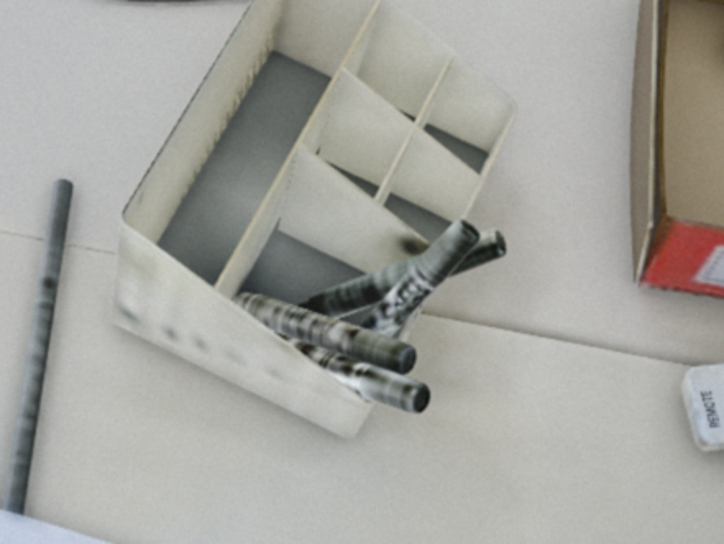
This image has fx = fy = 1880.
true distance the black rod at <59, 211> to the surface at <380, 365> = 214 millimeters
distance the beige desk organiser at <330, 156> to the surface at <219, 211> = 77 millimeters
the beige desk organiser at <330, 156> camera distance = 1134 millimeters
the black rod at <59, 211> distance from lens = 1083 millimeters
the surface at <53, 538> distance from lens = 992 millimeters
